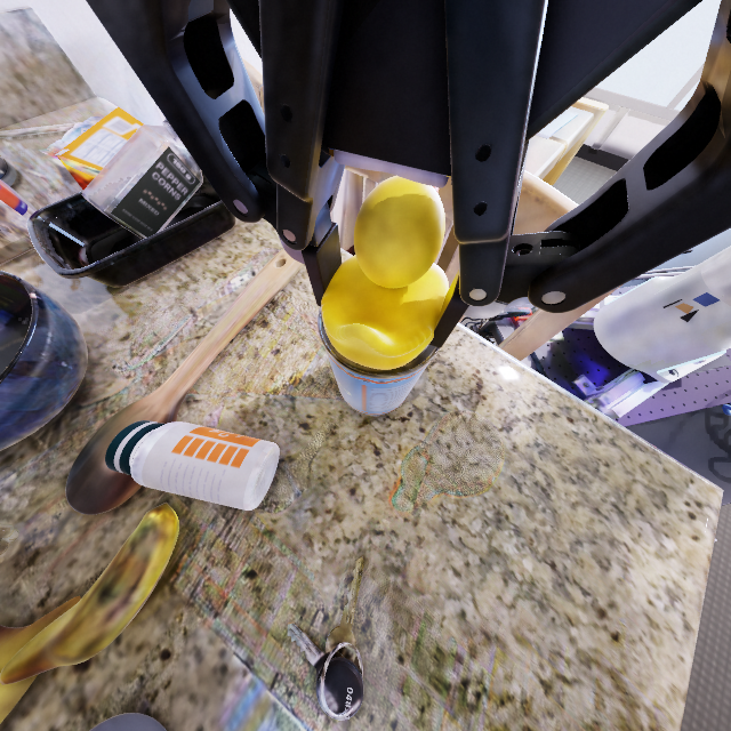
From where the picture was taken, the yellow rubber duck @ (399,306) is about 0.098 m away.
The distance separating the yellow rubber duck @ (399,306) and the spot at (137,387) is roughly 0.285 m.
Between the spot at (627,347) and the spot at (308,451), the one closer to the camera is the spot at (308,451).
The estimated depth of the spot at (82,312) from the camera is 0.264 m.
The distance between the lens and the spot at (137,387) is 0.228 m.
